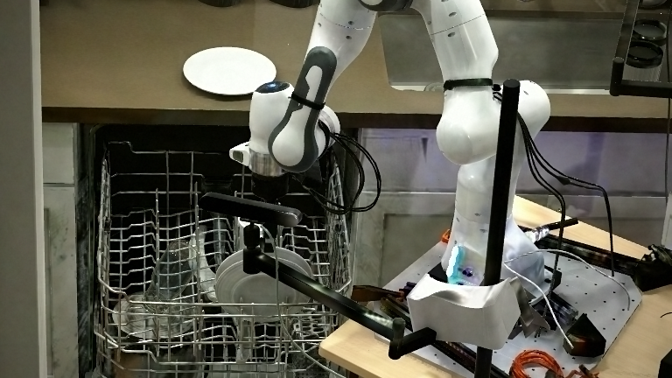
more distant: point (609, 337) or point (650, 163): Point (650, 163)
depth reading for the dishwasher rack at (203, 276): 446 cm
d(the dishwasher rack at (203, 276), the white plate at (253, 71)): 46 cm
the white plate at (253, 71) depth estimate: 450 cm
